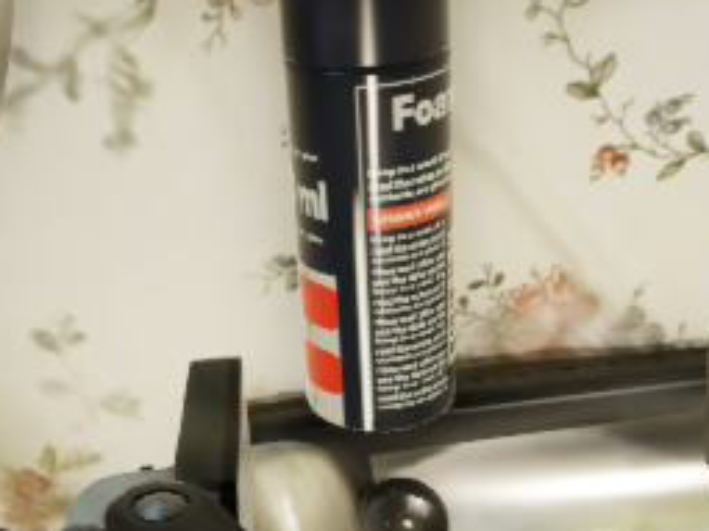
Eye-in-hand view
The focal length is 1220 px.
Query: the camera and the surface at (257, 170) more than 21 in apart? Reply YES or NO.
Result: NO
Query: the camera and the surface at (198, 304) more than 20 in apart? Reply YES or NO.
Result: NO
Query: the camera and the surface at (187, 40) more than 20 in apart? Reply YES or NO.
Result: NO
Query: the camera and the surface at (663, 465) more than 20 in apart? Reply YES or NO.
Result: NO
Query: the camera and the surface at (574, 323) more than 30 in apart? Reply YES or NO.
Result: NO
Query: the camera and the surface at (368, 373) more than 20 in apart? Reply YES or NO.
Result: NO
